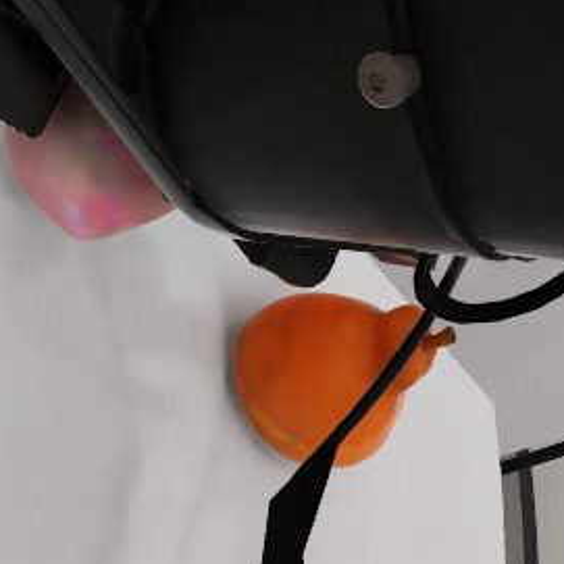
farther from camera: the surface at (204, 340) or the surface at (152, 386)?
The surface at (204, 340)
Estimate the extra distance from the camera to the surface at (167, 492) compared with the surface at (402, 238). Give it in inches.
4.3 inches
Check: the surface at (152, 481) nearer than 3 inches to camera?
No
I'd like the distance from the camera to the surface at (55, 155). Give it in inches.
4.7 inches
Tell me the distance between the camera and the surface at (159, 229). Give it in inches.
8.9 inches
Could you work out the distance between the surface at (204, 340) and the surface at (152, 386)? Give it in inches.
1.5 inches
